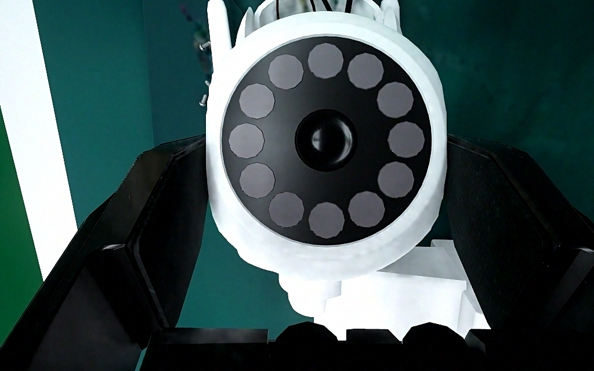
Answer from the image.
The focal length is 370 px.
**Question:** Given 1 inch, is the spot at [346, 156] nearer the camera than that? Reply YES or NO.
**Answer:** NO

**Question:** How far does the camera sit from the spot at [503, 45]? Reply in plain English.
**Answer:** It's 8.0 inches away.

**Question:** is the spot at [223, 127] further away than 5 inches from cam
Reply YES or NO.
**Answer:** NO

**Question:** What's the 3D distance the spot at [158, 219] to the spot at [346, 156]? Reply in plain English.
**Answer:** Somewhere around 1.9 inches.

**Question:** Between the spot at [158, 219] and the spot at [284, 194], what's closest to the camera? Reply in plain English.
**Answer:** The spot at [158, 219] is closer.

**Question:** The spot at [426, 283] is how far from the camera? Reply in plain English.
**Answer:** Maybe 7.3 inches.

**Question:** Tell me how far into the scene the spot at [216, 203] sits, measured from the camera. Reply in plain English.
**Answer:** I'd say 3.8 inches.

**Question:** Calculate the distance from the spot at [284, 194] to the spot at [216, 203]. Reply in plain English.
**Answer:** Roughly 0.7 inches.

